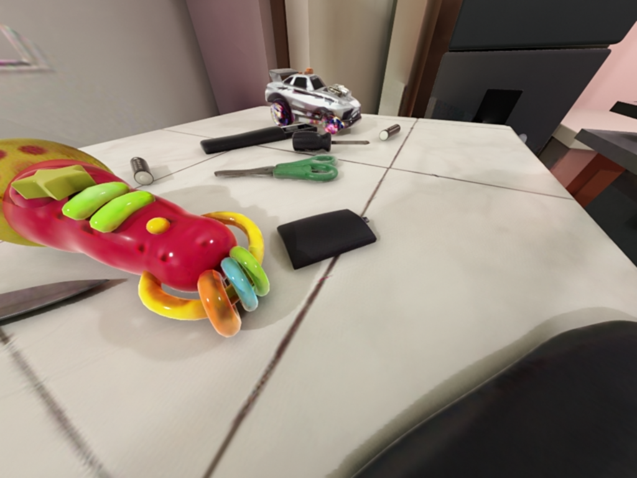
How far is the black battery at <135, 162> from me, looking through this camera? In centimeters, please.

~19.2cm

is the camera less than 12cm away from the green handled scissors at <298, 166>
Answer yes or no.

no

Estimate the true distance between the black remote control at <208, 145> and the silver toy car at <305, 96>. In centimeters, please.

~16.7cm

